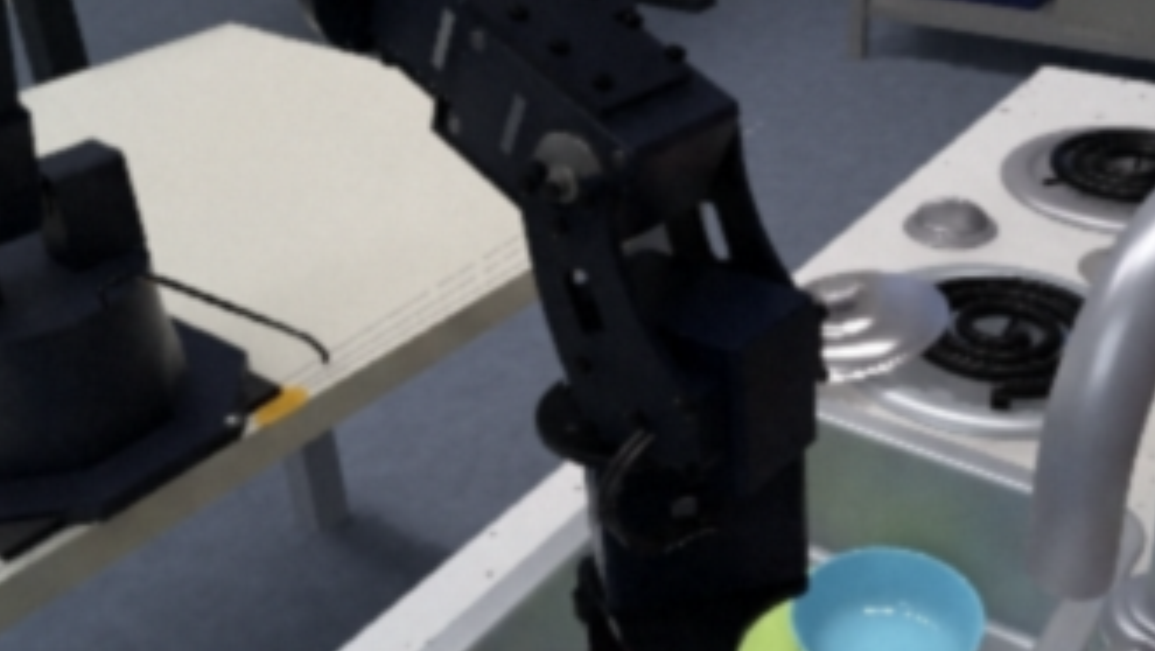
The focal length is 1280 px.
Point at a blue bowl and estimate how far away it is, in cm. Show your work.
Location: (890, 603)
Edge pixels: (795, 635), (983, 635)
Size in the image = 983 - 795 = 188 px
Actual size ~ 7.5 cm
Depth = focal length * actual size / size in the image = 1280 * 7.5 / 188 = 51.1 cm
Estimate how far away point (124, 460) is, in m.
0.542
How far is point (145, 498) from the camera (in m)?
0.535
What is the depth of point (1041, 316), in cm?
60.4
